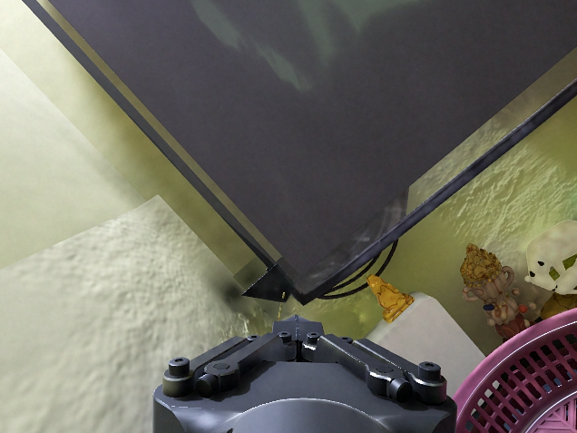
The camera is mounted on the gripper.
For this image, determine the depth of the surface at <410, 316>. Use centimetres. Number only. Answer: 50.8
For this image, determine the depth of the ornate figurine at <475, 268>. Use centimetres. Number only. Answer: 53.0
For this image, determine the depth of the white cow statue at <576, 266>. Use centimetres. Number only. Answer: 52.8
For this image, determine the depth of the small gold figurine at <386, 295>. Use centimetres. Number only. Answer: 51.4
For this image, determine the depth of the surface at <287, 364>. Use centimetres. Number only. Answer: 14.3
